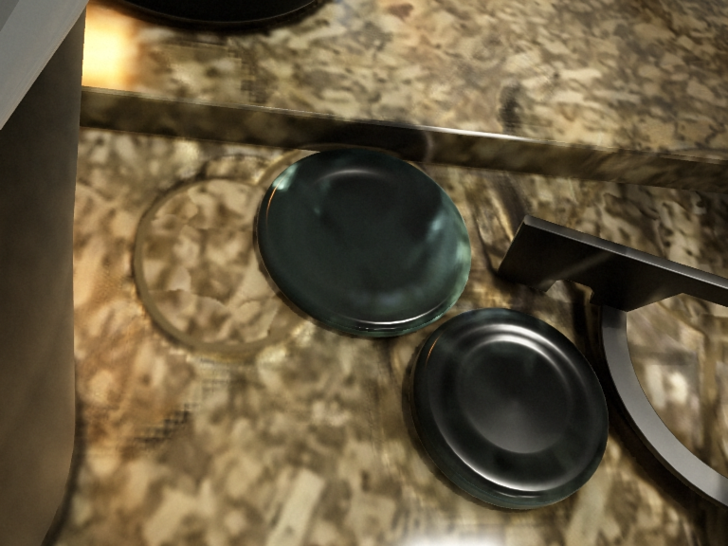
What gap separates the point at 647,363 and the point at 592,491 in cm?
6.5

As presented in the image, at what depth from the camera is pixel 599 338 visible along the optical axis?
0.982 feet

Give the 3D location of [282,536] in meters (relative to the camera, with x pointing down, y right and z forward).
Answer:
(0.085, -0.026, 0.238)

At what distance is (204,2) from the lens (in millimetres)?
301

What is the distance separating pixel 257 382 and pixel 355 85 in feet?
0.447

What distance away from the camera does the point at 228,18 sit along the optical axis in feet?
1.017

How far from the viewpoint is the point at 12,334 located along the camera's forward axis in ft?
0.325

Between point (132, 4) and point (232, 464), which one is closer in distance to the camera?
point (232, 464)

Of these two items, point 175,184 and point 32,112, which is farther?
point 175,184

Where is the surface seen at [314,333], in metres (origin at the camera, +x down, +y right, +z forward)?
(0.023, -0.019, 0.278)

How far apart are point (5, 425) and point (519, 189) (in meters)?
0.265

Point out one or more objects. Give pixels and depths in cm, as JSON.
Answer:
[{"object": "small burner cap", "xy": [510, 410], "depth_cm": 27.1}, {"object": "black stove grate", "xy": [532, 249], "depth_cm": 28.9}, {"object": "small dark disc", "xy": [340, 271], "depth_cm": 28.8}]

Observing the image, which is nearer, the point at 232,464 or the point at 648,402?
the point at 232,464

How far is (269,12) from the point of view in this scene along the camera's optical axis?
0.316 m

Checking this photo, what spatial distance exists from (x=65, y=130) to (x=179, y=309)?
184 mm

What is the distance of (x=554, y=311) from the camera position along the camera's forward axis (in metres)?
0.310

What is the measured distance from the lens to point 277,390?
0.263 metres

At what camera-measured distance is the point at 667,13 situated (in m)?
0.403
